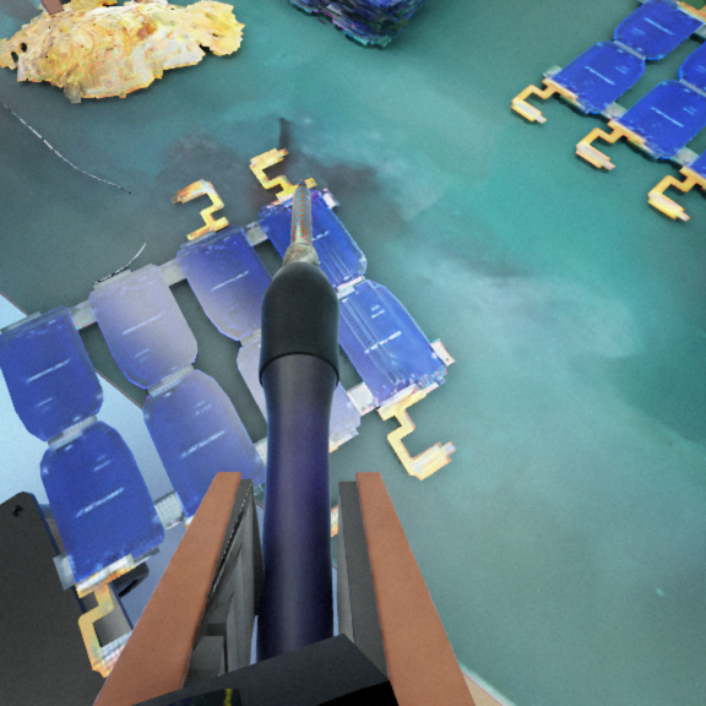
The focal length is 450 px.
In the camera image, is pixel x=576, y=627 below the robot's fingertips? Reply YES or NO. YES.
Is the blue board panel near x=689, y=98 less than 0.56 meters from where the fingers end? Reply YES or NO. YES
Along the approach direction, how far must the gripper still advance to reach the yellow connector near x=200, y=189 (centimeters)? About 16.8 centimeters.
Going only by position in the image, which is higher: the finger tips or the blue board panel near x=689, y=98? The blue board panel near x=689, y=98.
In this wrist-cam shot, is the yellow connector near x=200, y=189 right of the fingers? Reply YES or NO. NO
